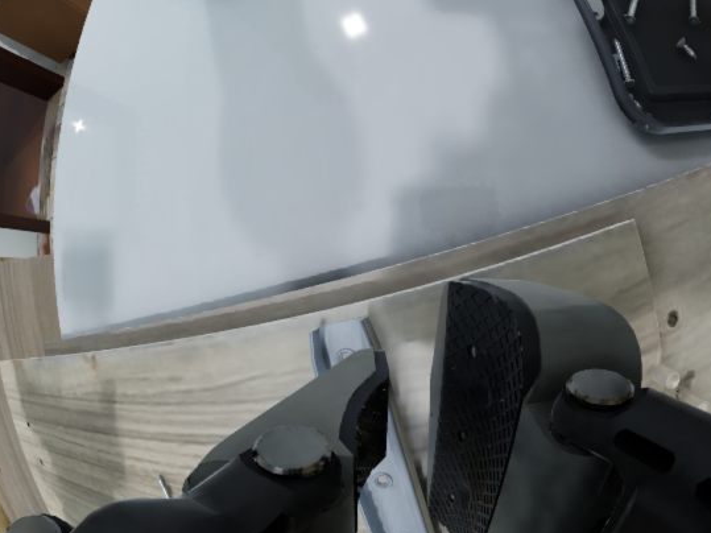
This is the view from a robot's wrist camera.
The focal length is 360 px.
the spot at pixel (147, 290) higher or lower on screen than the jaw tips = Higher.
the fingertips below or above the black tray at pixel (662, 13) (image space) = Below.
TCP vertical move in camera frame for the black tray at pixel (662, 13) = Up.
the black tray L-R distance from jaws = Right by 0.140 m.
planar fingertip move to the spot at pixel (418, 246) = Right by 0.011 m, up by 0.021 m.
